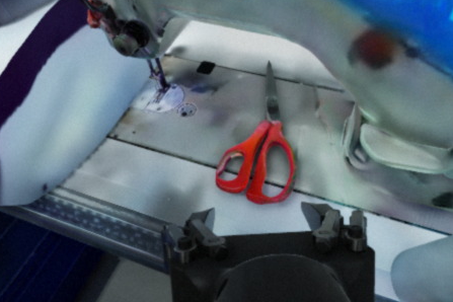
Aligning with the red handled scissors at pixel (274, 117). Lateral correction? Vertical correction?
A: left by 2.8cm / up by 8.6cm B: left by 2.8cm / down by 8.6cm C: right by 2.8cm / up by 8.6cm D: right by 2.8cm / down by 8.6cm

C: right by 2.8cm / up by 8.6cm

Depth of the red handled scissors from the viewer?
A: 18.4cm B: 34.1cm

B: 34.1cm

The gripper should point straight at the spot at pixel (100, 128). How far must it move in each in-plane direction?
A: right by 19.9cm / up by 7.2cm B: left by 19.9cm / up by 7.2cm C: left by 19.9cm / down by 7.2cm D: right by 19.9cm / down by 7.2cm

B: left by 19.9cm / up by 7.2cm

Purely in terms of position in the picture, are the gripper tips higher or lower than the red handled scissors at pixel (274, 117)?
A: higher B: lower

B: lower

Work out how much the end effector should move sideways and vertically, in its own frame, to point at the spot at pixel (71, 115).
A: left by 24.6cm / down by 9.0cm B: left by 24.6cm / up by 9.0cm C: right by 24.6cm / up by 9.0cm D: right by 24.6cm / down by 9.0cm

B: left by 24.6cm / up by 9.0cm

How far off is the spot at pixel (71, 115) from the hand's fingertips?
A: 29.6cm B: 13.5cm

A: 29.6cm

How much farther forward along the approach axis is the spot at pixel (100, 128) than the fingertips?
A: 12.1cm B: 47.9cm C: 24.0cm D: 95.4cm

A: 12.1cm

